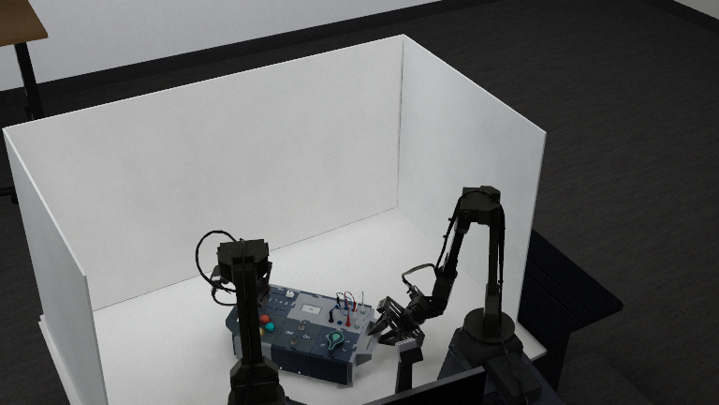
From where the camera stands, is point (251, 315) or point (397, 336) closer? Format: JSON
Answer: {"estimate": "point (251, 315)"}
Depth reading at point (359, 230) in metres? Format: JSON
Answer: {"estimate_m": 2.50}
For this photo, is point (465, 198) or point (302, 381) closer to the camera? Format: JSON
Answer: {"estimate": "point (465, 198)"}
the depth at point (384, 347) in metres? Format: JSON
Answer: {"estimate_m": 2.09}
